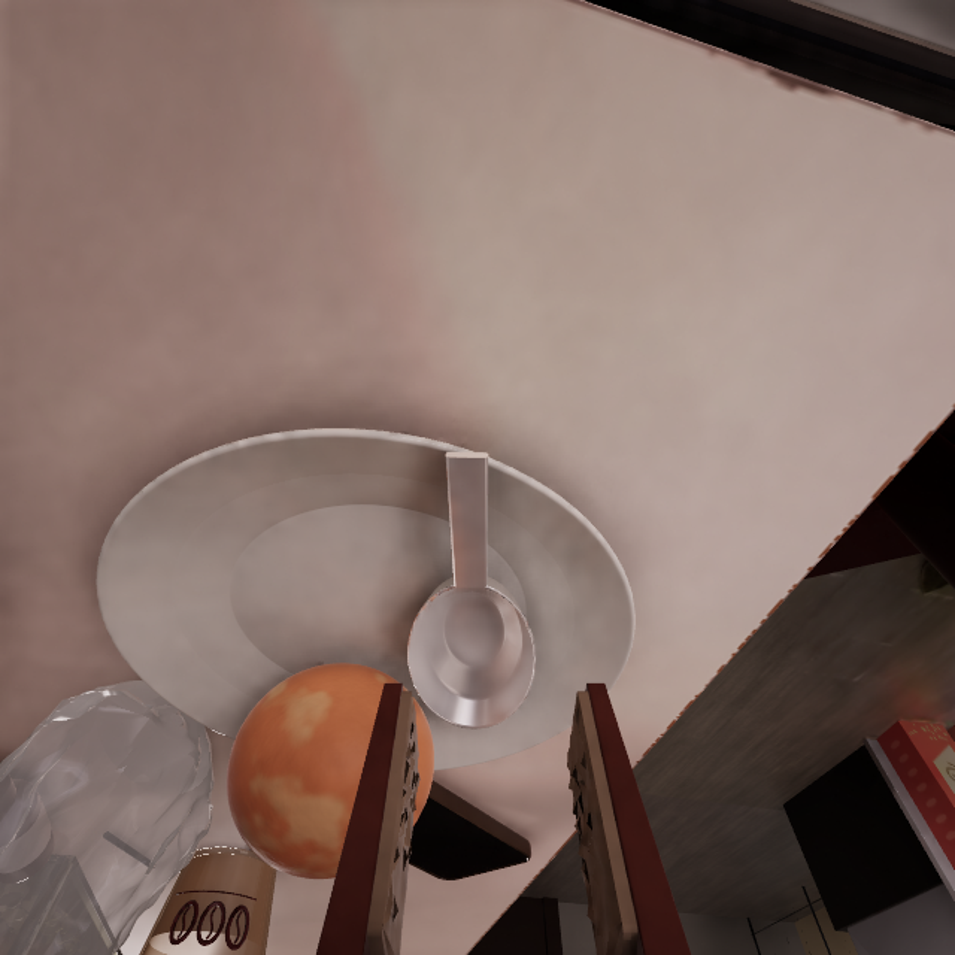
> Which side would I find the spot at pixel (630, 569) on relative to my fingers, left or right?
The answer is right.
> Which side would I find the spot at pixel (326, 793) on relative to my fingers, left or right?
The answer is left.
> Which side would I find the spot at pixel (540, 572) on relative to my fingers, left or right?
The answer is right.
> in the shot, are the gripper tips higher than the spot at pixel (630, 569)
No.
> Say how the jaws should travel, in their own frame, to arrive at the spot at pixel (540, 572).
The TCP reaches the spot at pixel (540, 572) after a tool-frame translation of 0.019 meters to the right, 0.028 meters down and 0.082 meters forward.
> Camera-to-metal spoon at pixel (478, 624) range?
I'd estimate 0.217 meters.
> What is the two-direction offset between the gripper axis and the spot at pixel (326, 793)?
Go 0.053 meters to the left and 0.079 meters down.
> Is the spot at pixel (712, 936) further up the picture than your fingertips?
No.
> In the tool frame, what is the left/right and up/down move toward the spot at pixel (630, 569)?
In the end effector's frame, pointing the fingers straight at the spot at pixel (630, 569) calls for a shift of 0.055 meters to the right and 0.035 meters down.
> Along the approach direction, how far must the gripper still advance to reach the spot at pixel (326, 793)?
0.032 meters.
